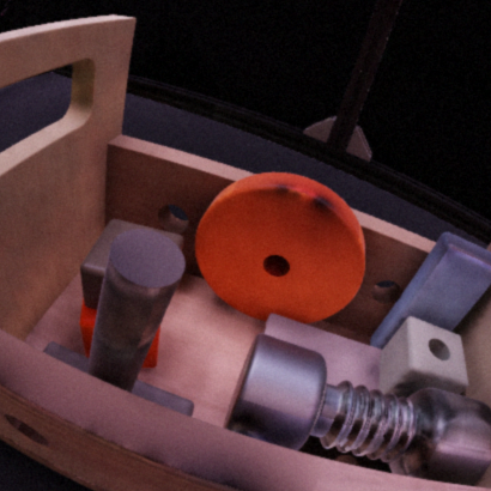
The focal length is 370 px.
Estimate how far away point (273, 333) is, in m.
0.158
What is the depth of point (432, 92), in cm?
30.6
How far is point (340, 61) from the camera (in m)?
0.325
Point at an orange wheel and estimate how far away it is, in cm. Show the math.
Location: (314, 261)
Endpoints: (195, 248), (365, 248)
Size in pixels = 365 - 195 = 170 px
Physical size: about 7.0 cm
Distance = focal length * physical size / size in pixels = 370 * 7.0 / 170 = 15.2 cm
